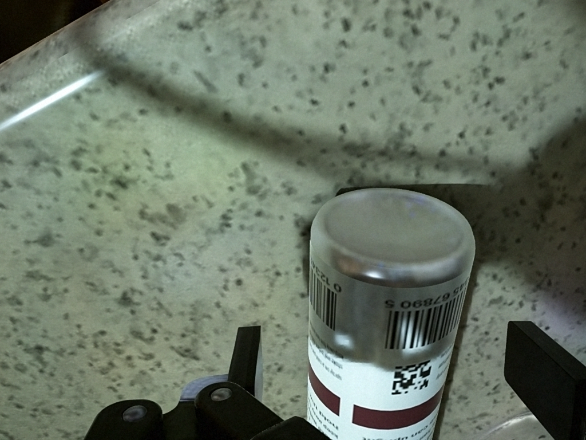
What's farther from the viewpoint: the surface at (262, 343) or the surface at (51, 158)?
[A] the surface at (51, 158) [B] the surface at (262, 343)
[B]
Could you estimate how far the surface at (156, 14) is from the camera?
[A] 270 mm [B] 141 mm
[B]
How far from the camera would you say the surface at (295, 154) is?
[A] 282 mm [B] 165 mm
[B]
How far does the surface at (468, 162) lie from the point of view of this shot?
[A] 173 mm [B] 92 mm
[A]
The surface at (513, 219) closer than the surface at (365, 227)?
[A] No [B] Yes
[A]
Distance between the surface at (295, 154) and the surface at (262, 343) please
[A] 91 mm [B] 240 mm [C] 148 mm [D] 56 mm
[A]
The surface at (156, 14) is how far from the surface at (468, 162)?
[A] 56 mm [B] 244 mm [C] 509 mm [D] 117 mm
[D]
